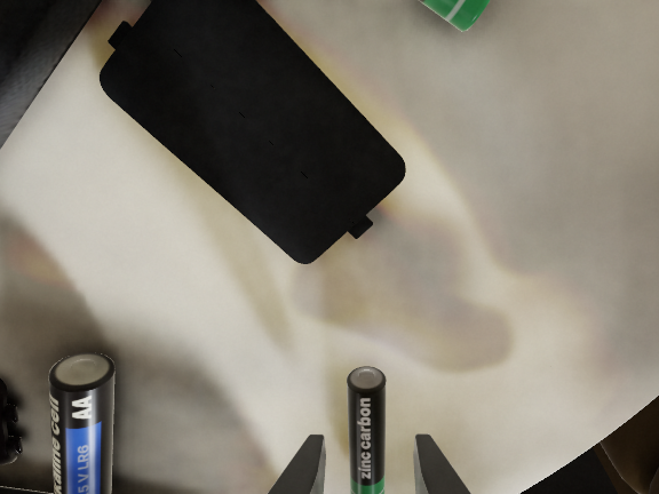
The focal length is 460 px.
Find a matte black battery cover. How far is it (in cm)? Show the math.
Position in the image: (331, 159)
Edge pixels: (199, 177), (307, 55)
Size in pixels = sqrt((307 - 199)**2 + (177 - 55)**2) = 163 px
True size ~ 3.5 cm
Distance from the camera = focal length * true size / size in pixels = 460 * 3.5 / 163 = 9.9 cm
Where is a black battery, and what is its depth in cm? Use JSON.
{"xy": [370, 476], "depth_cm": 12.5}
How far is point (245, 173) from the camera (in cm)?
9.8
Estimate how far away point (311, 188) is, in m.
0.099
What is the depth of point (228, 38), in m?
0.087
